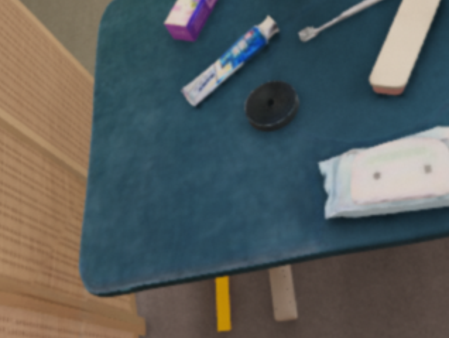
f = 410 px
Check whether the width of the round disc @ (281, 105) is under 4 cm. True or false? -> false
